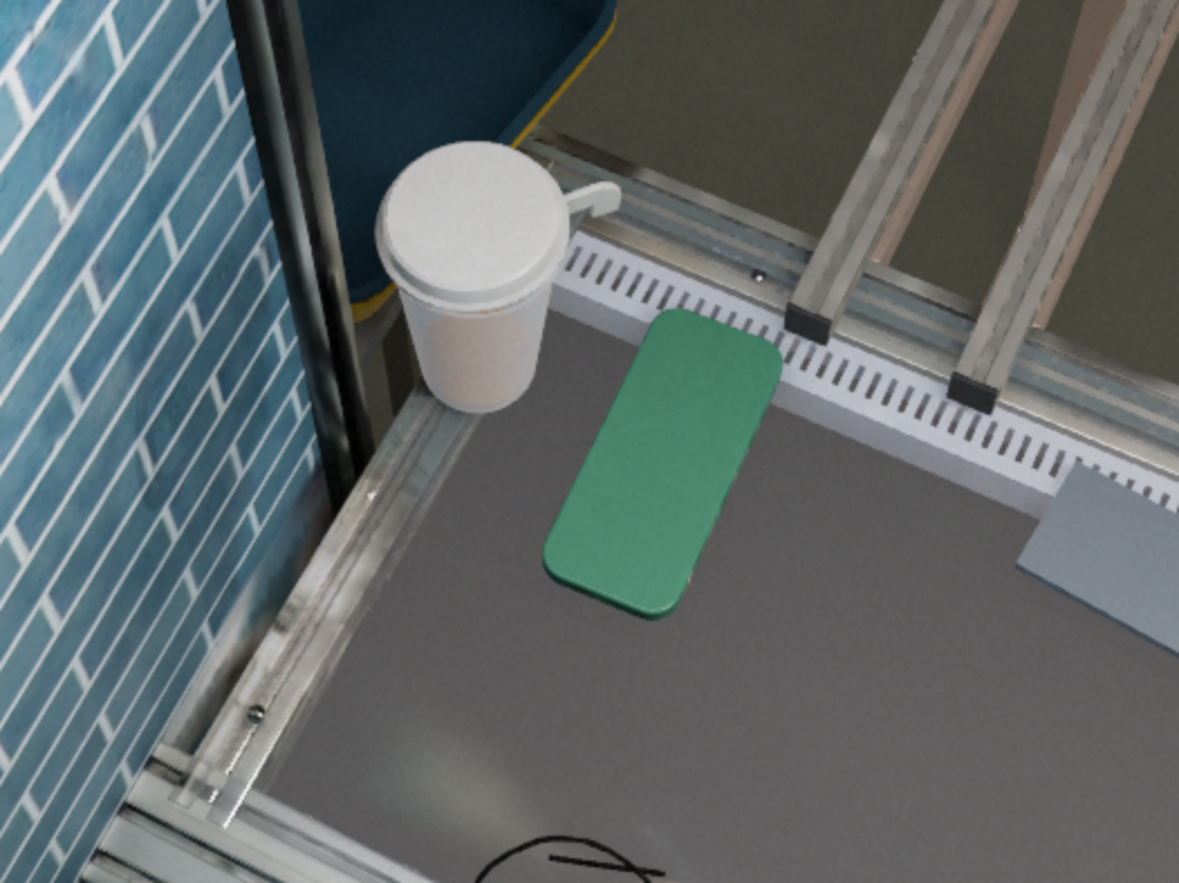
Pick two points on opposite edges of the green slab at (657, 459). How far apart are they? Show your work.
Physical size ≈ 8.9 cm
Edges: (598, 432), (730, 492)
Size in pixels = √((730 − 598)² + (492 − 432)²) = 145 px
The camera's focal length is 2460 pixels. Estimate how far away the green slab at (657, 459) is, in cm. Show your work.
Depth = focal length × physical size ÷ size in pixels = 2460 × 8.9 ÷ 145 = 151.0 cm
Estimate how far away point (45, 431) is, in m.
1.109
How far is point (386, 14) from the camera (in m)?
1.697
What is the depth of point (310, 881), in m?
1.393
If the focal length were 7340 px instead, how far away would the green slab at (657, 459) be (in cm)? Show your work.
Depth = focal length × physical size ÷ size in pixels = 7340 × 8.9 ÷ 145 = 450.5 cm
